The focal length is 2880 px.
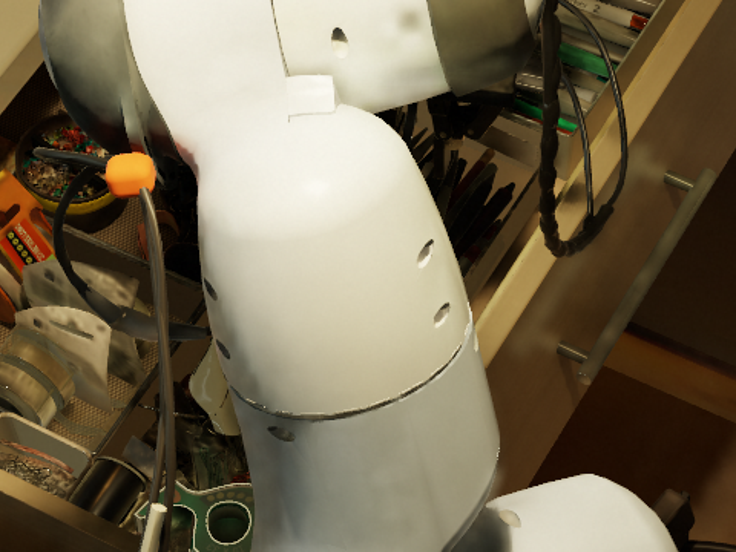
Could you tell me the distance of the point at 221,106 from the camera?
1198mm

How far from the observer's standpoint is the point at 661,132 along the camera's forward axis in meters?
1.95

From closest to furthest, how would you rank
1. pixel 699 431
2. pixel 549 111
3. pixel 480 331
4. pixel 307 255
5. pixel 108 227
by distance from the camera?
pixel 307 255 → pixel 549 111 → pixel 480 331 → pixel 108 227 → pixel 699 431

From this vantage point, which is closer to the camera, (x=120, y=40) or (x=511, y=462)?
(x=120, y=40)

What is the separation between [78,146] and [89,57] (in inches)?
34.14

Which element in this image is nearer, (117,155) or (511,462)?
(117,155)

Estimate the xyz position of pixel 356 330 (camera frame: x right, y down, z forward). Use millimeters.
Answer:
(-5, 22, 1175)

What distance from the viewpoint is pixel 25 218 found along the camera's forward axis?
6.479 feet

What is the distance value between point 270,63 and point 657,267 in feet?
2.63

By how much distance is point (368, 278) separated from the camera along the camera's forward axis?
1169 mm

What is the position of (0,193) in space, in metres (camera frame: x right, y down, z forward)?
(-0.252, -0.056, 1.969)

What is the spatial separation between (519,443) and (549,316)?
0.325 feet

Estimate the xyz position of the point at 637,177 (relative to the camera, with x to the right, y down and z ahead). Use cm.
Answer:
(18.1, -6.7, 193.9)

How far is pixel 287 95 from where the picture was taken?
3.911 feet

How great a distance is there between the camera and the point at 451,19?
3.886 ft

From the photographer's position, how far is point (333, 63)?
119.5 centimetres

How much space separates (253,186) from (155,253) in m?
0.06

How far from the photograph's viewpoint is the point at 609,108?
2098 millimetres

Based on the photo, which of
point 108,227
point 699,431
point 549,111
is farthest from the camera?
point 699,431

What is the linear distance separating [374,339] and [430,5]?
0.457 ft

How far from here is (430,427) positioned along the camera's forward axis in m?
1.21

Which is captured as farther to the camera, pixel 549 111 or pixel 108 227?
pixel 108 227

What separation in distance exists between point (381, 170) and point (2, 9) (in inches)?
32.02
